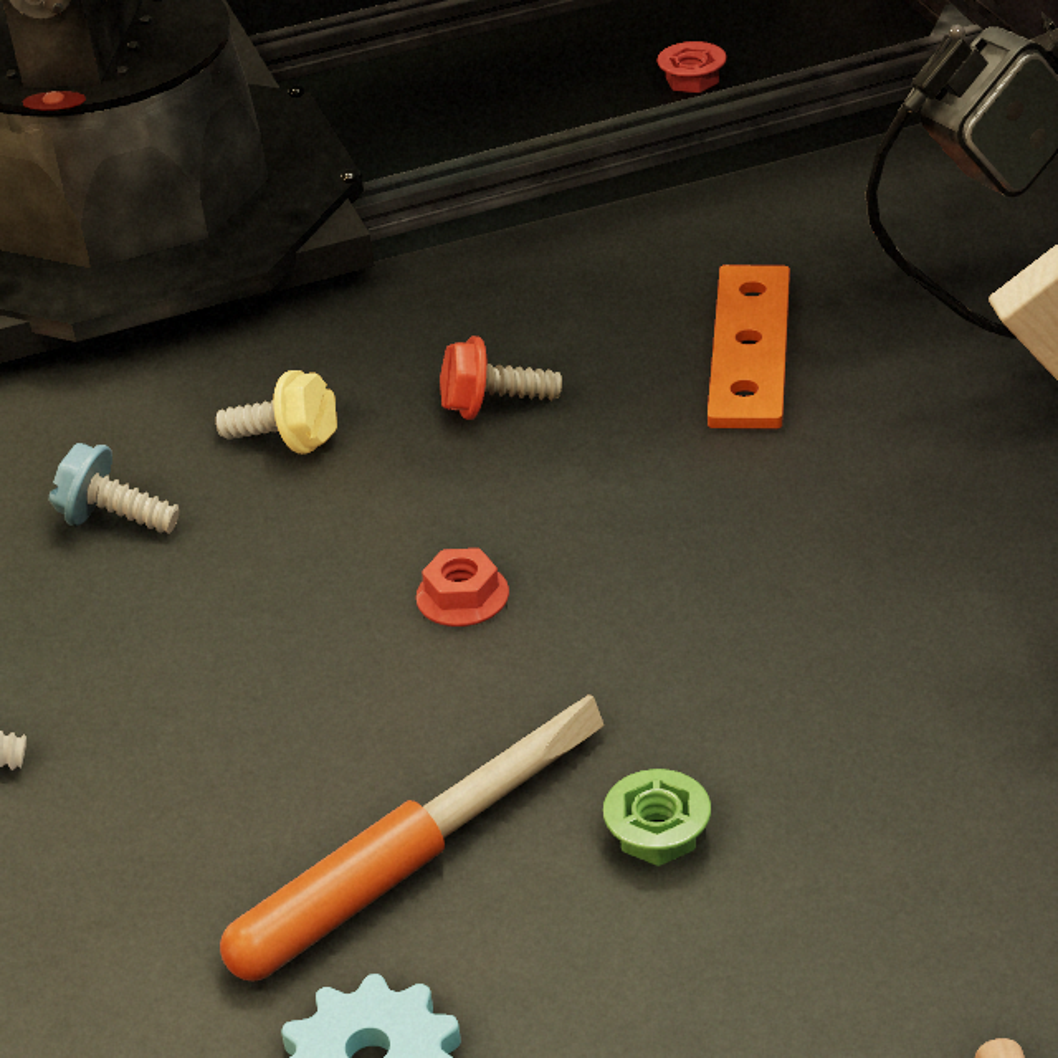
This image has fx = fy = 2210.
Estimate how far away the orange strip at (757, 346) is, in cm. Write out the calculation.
Real size ≈ 2.9 cm
Edge pixels: (714, 345), (785, 348)
Size in pixels = √((785 − 714)² + (348 − 345)²) = 71 px
Distance = focal length × real size ÷ size in pixels = 2210 × 2.9 ÷ 71 = 90.3 cm
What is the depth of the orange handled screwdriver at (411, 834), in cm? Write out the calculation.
Real size ≈ 2.0 cm
Edge pixels: (394, 810), (430, 861)
Size in pixels = √((430 − 394)² + (861 − 810)²) = 62 px
Distance = focal length × real size ÷ size in pixels = 2210 × 2.0 ÷ 62 = 71.3 cm
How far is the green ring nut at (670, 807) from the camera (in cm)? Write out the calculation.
Real size ≈ 3.4 cm
Edge pixels: (614, 836), (705, 790)
Size in pixels = √((705 − 614)² + (836 − 790)²) = 102 px
Distance = focal length × real size ÷ size in pixels = 2210 × 3.4 ÷ 102 = 73.7 cm
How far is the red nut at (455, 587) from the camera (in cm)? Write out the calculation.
Real size ≈ 3.3 cm
Edge pixels: (418, 587), (508, 587)
Size in pixels = 508 − 418 = 90 px
Distance = focal length × real size ÷ size in pixels = 2210 × 3.3 ÷ 90 = 81.0 cm
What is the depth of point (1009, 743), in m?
0.734
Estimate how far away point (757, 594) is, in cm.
80.1
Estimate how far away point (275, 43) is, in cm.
112.5
